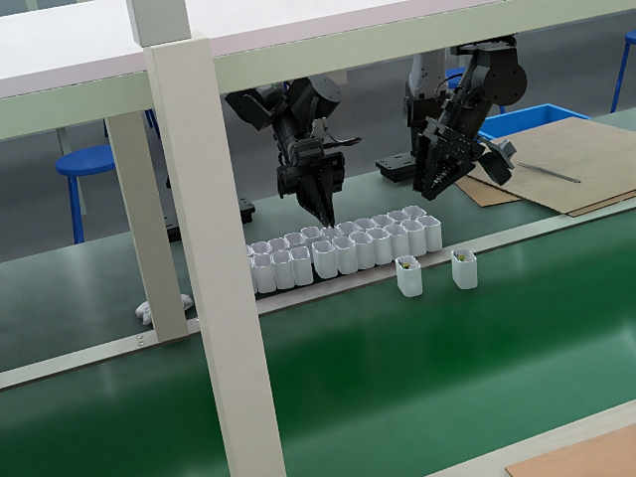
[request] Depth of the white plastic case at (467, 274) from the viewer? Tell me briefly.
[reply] That's 1.135 m.
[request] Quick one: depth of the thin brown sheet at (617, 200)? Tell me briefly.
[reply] 1.342 m.
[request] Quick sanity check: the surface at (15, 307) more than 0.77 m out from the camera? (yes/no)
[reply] yes
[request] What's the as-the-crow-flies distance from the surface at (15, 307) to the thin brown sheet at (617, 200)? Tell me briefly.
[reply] I get 0.967 m.
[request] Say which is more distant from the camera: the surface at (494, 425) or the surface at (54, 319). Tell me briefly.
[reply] The surface at (54, 319) is deeper.
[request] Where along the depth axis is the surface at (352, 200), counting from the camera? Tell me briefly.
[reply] Roughly 1.494 m.
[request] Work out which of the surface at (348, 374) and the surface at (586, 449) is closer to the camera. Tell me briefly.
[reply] The surface at (586, 449) is nearer the lens.
